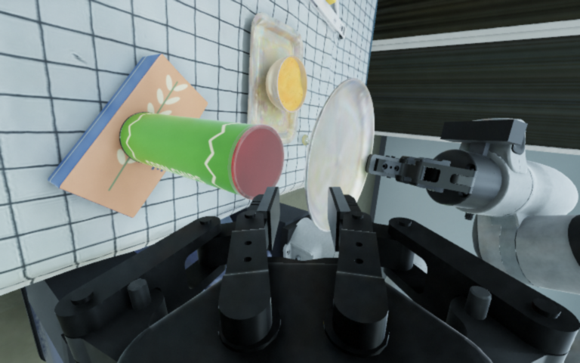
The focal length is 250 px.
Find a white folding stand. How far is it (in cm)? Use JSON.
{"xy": [336, 22], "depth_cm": 73.3}
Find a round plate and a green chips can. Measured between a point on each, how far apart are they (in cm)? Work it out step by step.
Round plate: at (340, 145), depth: about 23.9 cm
Green chips can: at (155, 136), depth: about 26.6 cm
Gap in the image plane: about 18.8 cm
Depth gap = 26.6 - 23.9 = 2.7 cm
Straight-line distance = sqrt(gap in the image plane^2 + depth gap^2) = sqrt(18.8^2 + 2.7^2) = 19.0 cm
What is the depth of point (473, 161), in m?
0.306
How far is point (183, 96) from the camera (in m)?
0.366
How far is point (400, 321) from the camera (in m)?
0.062
